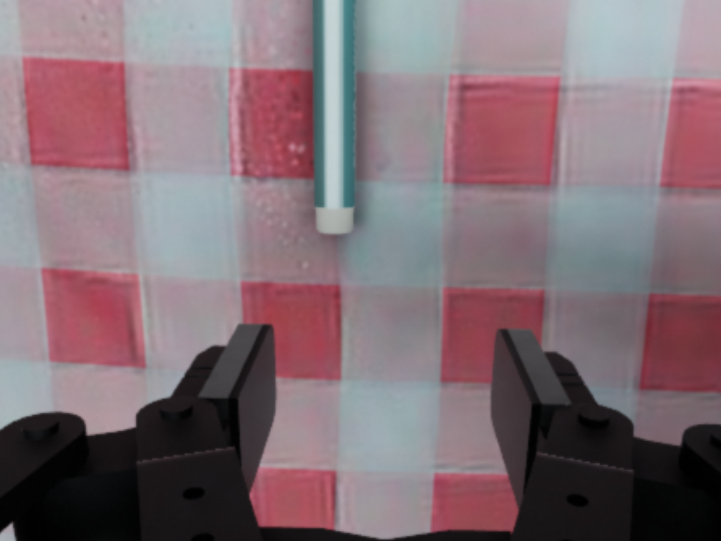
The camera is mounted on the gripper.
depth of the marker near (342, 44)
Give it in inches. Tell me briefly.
Close to 10.6 inches.
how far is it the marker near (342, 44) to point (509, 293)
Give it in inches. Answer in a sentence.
They're about 4.5 inches apart.
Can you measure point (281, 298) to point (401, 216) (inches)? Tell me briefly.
About 2.3 inches apart.
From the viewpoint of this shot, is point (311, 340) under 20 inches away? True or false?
True
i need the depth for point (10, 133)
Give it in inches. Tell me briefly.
11.6 inches.
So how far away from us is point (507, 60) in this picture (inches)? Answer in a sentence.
It's roughly 11.0 inches from the lens.
